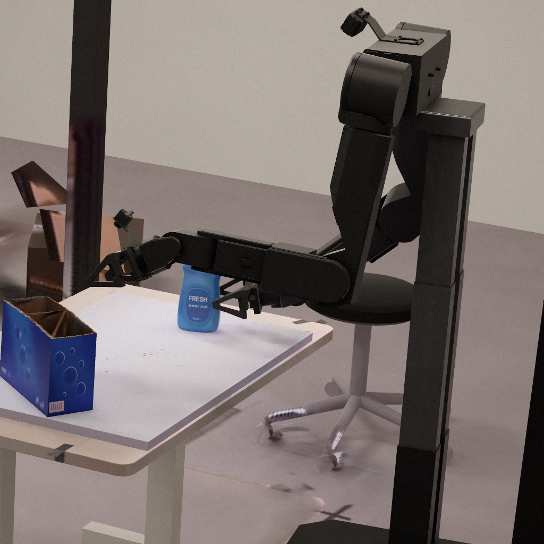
Give an estimate of the distance between the spot at pixel (446, 330) and the open blue cardboard box at pixel (34, 358). Answer in feet. Roughly is fine.
Answer: 3 feet.
Where along the depth axis is the open blue cardboard box at pixel (34, 358), counting from the camera? Answer in feet. Roughly is fine.
Answer: 13 feet.
How far from the spot at pixel (390, 131) is the spot at pixel (119, 224)? Answer in feet. Roughly is fine.
Answer: 2 feet.
Please report the distance between the lens and the spot at pixel (47, 416). Answer in feet. Roughly is fine.
Answer: 13 feet.
The spot at pixel (224, 246): more than 20 feet from the lens or not?
Answer: No.
How far from the camera would you say the spot at pixel (456, 253) is? Answer in feet. Roughly is fine.
Answer: 13 feet.
Quick one: depth of the spot at pixel (119, 224)? Answer in feet. Roughly is fine.
Answer: 13 feet.
